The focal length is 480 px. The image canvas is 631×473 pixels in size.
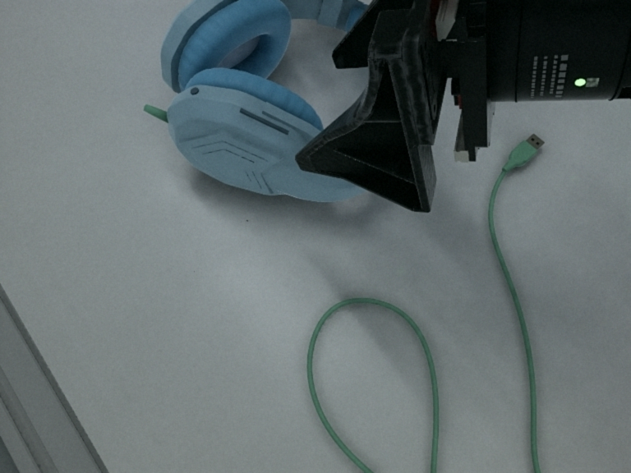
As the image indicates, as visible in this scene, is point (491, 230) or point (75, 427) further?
point (491, 230)

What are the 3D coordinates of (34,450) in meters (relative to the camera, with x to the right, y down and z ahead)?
(-0.188, 0.143, 0.318)

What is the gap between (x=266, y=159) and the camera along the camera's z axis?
0.313 metres

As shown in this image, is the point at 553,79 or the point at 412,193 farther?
the point at 412,193

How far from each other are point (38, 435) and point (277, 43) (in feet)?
1.089

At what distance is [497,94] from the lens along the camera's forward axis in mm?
204

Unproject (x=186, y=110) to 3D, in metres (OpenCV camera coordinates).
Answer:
(-0.082, -0.080, 0.303)

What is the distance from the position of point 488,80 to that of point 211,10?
215 mm

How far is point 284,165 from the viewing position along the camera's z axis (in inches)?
12.50

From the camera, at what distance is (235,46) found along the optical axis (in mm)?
340

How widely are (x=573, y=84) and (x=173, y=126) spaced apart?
23.6cm

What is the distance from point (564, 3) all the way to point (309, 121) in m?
0.171

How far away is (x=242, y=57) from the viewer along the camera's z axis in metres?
0.391

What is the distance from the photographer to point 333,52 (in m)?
0.295

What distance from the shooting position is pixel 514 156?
38.4 cm

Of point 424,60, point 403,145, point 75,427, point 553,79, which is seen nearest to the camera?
point 424,60

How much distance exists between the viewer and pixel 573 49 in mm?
178

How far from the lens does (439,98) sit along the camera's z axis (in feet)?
0.649

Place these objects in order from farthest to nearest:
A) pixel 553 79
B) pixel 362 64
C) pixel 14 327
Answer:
pixel 14 327 > pixel 362 64 > pixel 553 79

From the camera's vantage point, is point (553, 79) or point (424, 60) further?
point (553, 79)

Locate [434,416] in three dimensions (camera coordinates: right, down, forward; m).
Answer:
(0.078, 0.118, 0.312)

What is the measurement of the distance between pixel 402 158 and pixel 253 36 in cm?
18.6

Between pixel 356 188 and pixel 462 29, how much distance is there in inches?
7.01
